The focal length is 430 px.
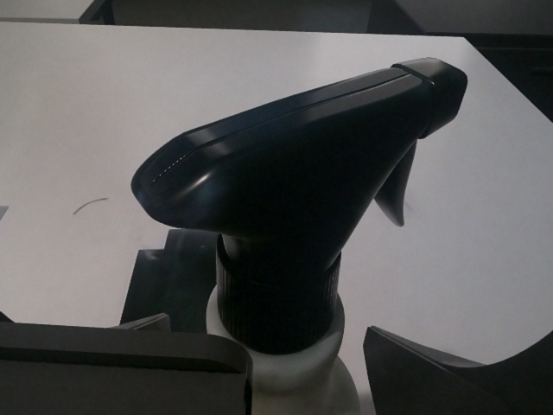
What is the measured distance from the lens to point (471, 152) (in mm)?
540

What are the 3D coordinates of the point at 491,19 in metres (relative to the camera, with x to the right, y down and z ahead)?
(0.581, -0.508, 1.169)

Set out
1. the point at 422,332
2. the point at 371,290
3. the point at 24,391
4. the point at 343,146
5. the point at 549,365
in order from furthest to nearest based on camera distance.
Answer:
1. the point at 371,290
2. the point at 422,332
3. the point at 343,146
4. the point at 549,365
5. the point at 24,391

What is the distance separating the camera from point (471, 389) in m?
0.083

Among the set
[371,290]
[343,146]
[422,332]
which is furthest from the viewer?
[371,290]

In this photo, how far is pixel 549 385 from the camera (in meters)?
0.063

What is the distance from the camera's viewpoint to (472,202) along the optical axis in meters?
0.464

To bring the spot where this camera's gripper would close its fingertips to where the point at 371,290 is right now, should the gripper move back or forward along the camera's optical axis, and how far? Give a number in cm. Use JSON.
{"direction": "forward", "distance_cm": 20.2}

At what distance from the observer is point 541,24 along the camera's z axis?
3.786ft

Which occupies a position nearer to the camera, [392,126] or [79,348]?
[79,348]

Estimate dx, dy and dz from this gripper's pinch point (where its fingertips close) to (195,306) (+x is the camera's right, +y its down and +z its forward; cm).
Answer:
(-6.1, 3.3, 18.2)

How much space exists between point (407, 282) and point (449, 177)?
0.179 meters

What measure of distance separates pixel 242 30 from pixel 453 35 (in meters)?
0.561

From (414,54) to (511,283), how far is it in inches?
20.89

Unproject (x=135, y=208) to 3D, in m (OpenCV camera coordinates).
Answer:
(-0.141, 0.001, 0.432)

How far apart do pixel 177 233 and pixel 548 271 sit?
0.342m

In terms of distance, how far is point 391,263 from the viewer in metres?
0.391

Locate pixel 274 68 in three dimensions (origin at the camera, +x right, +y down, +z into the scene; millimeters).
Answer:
(-4, -227, 708)

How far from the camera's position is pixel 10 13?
85.4cm

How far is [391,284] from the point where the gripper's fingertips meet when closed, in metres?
0.233

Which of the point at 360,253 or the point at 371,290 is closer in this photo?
the point at 371,290

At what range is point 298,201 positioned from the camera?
0.083 meters

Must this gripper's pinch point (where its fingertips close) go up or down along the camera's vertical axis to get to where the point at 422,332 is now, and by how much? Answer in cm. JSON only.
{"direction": "down", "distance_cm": 5.1}

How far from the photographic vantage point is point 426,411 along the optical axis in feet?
0.341

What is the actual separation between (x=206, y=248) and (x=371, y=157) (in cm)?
31.8

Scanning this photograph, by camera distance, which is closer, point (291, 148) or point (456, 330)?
point (291, 148)

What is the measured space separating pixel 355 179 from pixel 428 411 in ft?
0.194
